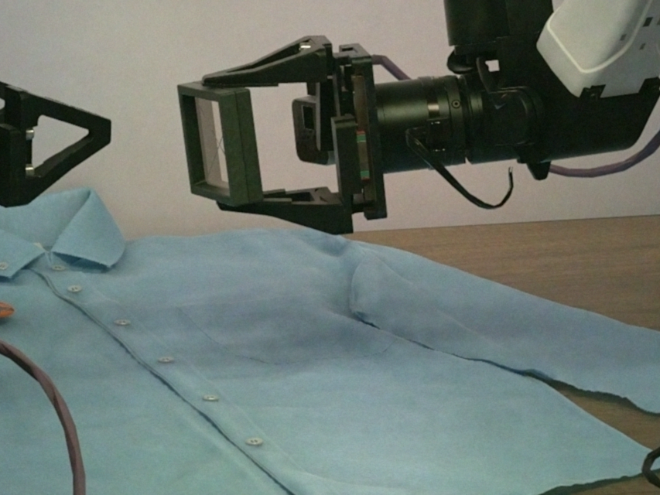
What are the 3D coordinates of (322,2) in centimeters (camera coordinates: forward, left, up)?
(243.7, 0.6, 18.7)

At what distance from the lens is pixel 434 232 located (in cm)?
244.9

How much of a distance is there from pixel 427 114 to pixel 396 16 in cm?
51.5

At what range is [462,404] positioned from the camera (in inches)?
79.14

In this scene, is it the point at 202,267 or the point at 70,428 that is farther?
the point at 202,267

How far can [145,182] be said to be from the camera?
2.428 metres

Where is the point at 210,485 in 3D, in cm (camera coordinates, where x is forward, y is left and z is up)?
(184.4, 6.9, -13.8)

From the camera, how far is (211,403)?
78.32 inches

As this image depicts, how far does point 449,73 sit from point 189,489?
0.727 metres

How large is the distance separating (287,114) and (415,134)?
0.510 meters

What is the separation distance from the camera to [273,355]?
210.4 cm

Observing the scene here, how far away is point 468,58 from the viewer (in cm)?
197.7

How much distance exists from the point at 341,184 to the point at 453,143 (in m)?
0.074

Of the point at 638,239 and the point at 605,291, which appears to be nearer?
the point at 605,291

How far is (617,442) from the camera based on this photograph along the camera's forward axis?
194.9 centimetres

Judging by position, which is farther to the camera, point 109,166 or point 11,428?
point 109,166

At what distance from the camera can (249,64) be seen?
1.971 m
